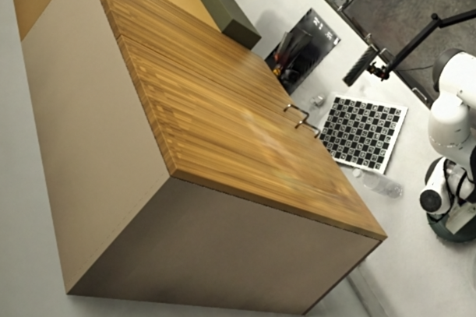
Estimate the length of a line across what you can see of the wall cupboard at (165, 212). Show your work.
Physical size ≈ 90.1 cm
Opposite edges: (27, 81), (271, 312)
Size in the image = √((271 − 27)² + (312 − 81)²) = 336 px
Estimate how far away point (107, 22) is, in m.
1.295
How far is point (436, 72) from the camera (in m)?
1.361
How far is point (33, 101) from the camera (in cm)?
141.4
